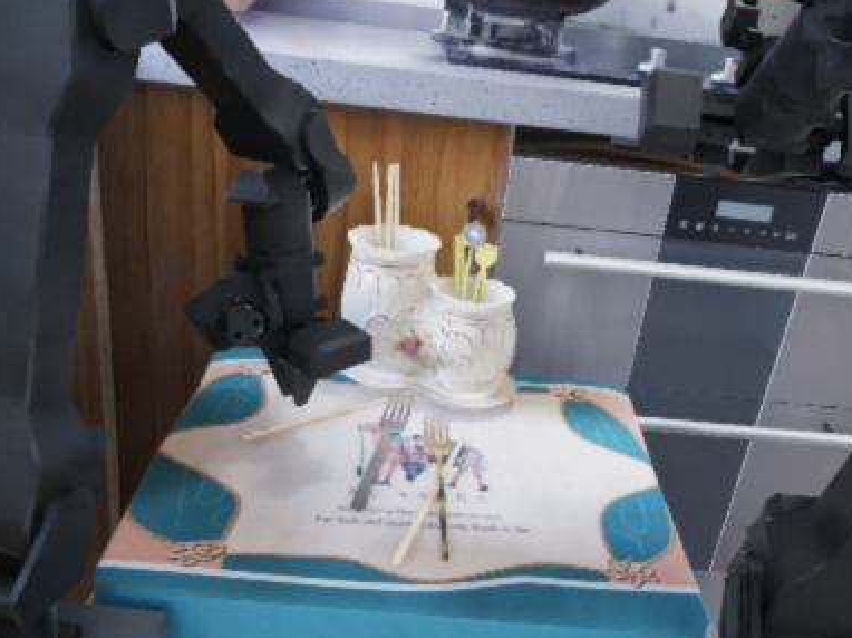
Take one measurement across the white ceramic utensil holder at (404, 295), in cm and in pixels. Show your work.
Physical size ≈ 16.8 cm
Edge pixels: (429, 234), (429, 396)
Size in the image = 396 − 234 = 162 px
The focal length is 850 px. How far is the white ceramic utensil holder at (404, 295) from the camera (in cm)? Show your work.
Distance from the camera = focal length × physical size / size in the image = 850 × 16.8 / 162 = 88.1 cm
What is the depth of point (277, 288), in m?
0.707
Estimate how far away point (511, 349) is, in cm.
85.9
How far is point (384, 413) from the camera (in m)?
0.844
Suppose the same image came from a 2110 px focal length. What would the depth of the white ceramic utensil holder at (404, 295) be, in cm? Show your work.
Distance from the camera = focal length × physical size / size in the image = 2110 × 16.8 / 162 = 218.8 cm
